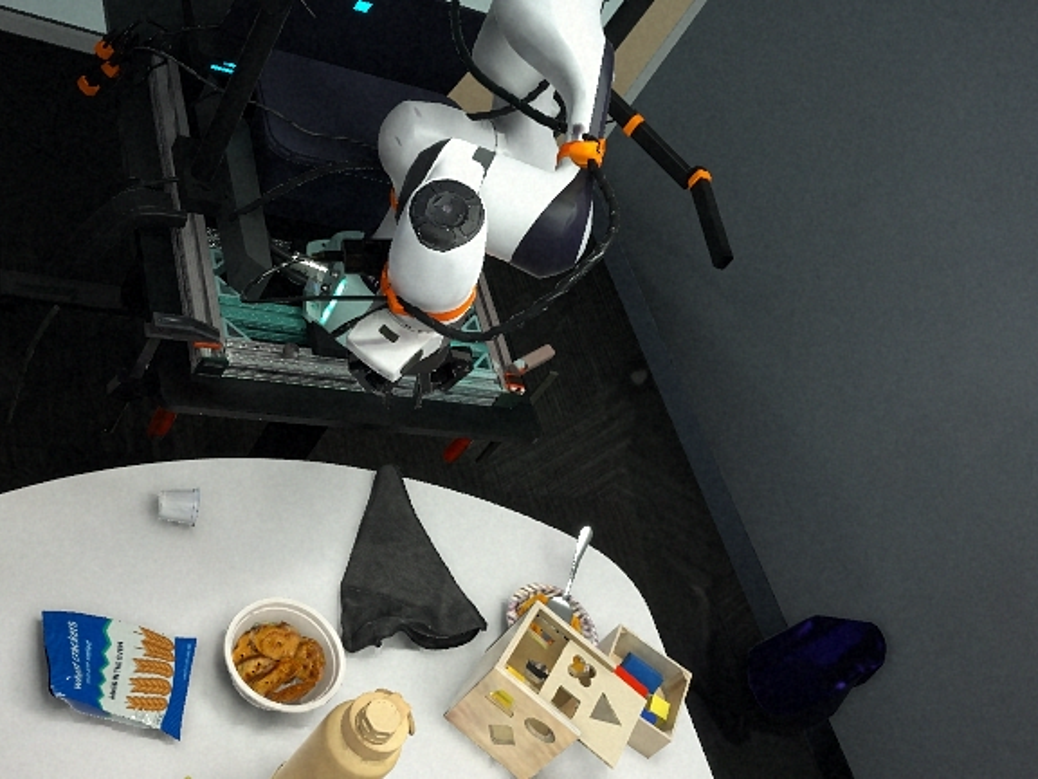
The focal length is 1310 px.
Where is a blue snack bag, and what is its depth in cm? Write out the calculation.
Position in the image: (125, 668)
Endpoints: (45, 655), (187, 689)
Span in the image = √((187 - 45)² + (689 - 655)²) = 146 px
Actual span ≈ 17.0 cm
Depth = focal length × actual span / span in the image = 1310 × 17.0 / 146 = 152.5 cm
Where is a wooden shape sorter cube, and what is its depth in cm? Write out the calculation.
Position in the image: (541, 713)
Endpoints: (484, 653), (617, 762)
Span in the image = √((617 - 484)² + (762 - 653)²) = 172 px
Actual span ≈ 22.6 cm
Depth = focal length × actual span / span in the image = 1310 × 22.6 / 172 = 172.1 cm
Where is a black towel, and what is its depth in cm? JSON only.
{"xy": [390, 549], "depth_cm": 182.4}
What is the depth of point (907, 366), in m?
2.972
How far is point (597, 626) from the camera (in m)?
1.954
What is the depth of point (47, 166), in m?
2.997
